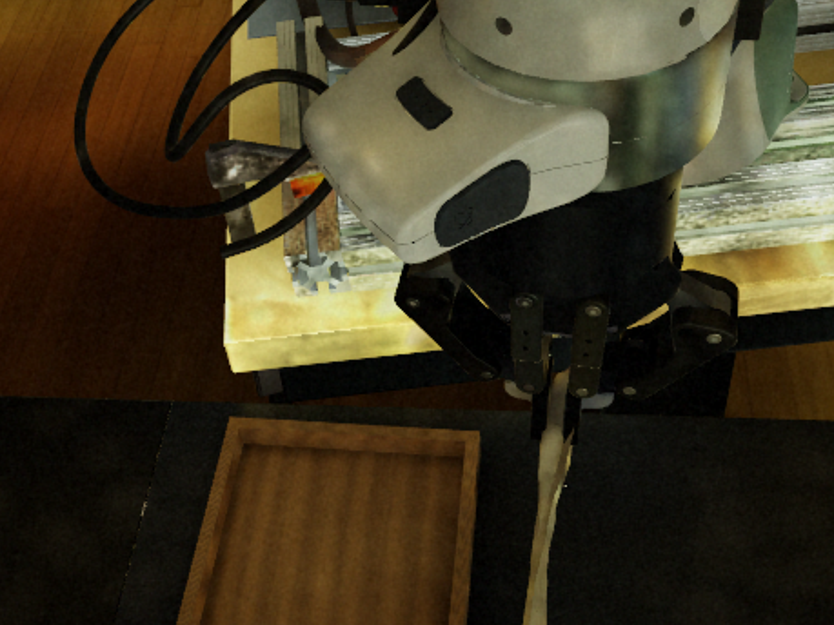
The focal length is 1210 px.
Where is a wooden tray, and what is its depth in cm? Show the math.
Pixel: (415, 438)
Opposite edges: (239, 429), (464, 443)
Span in pixels = √((464 − 239)² + (443 − 429)²) = 225 px
Real span ≈ 14.3 cm
Depth = focal length × real span ÷ span in pixels = 1210 × 14.3 ÷ 225 = 76.9 cm
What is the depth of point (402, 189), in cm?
34.6
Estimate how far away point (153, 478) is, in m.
0.784
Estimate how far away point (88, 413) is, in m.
0.829
